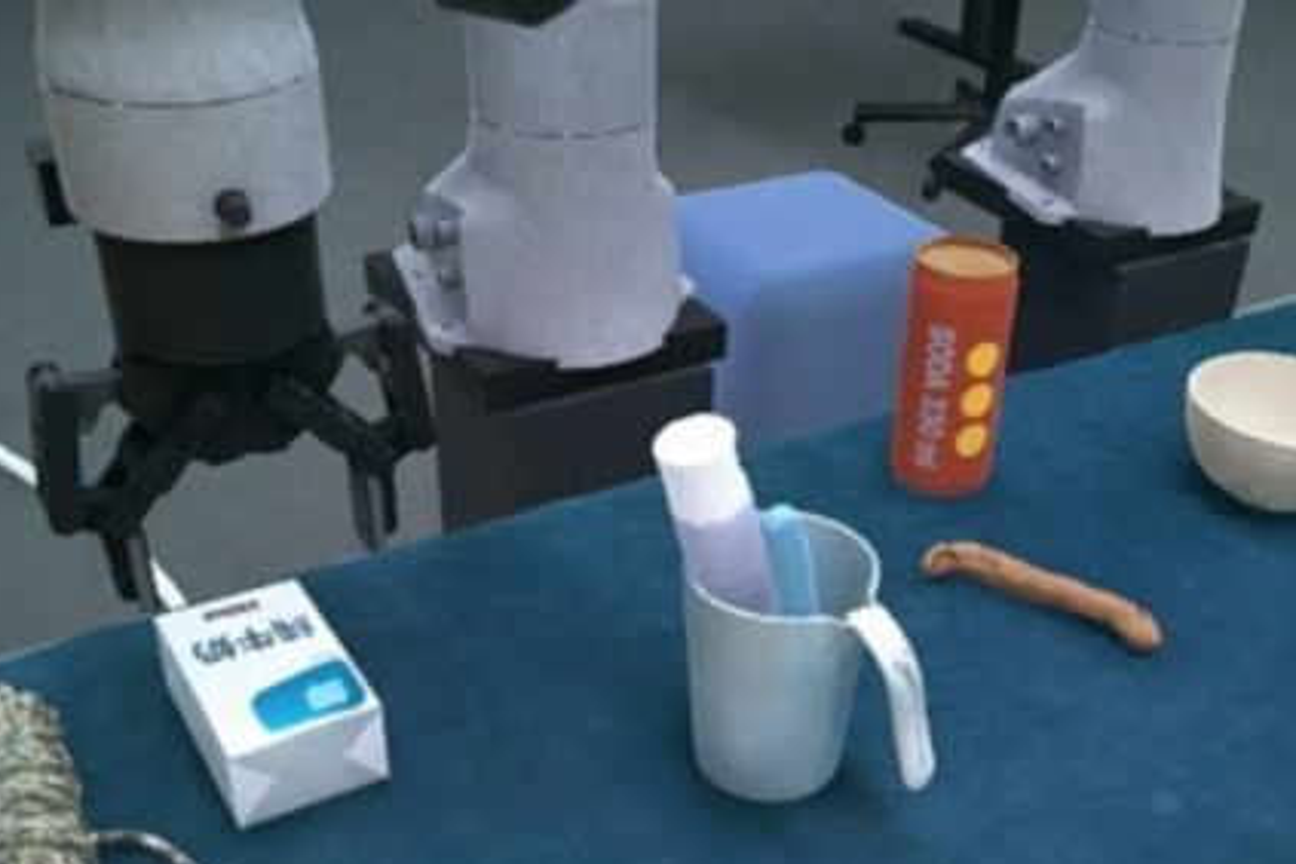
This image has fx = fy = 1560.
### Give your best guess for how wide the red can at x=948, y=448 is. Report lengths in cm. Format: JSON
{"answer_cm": 5.7}

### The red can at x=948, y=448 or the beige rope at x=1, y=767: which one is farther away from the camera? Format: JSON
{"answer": "red can"}

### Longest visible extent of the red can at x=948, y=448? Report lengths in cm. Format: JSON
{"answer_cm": 14.5}

